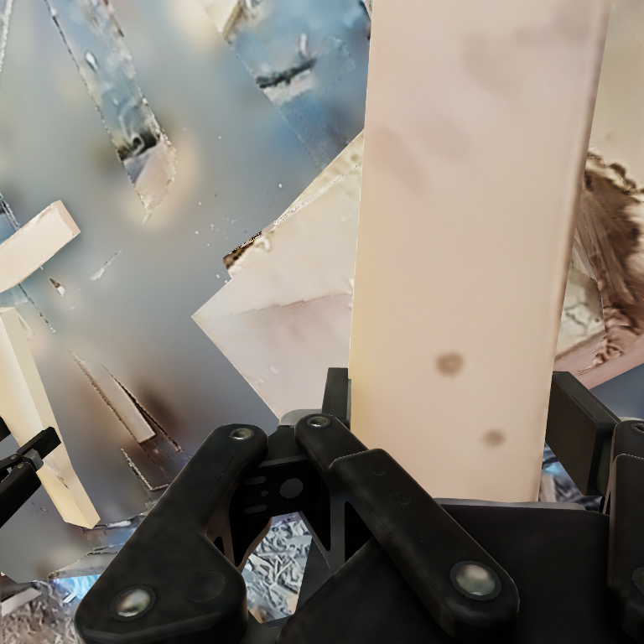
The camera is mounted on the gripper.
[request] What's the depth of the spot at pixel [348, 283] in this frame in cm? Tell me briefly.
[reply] It's roughly 31.0 centimeters from the lens.
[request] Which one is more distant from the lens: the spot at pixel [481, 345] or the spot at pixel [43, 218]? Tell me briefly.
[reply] The more distant is the spot at pixel [43, 218].
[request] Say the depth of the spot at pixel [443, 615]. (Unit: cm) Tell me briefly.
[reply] Close to 6.5 centimeters.
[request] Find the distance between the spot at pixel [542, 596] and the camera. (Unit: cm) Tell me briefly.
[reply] Around 7.2 centimeters.
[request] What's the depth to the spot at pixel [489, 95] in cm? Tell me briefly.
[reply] Around 12.6 centimeters.
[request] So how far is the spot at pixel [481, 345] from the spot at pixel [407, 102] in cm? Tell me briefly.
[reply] Roughly 7.4 centimeters in a straight line.
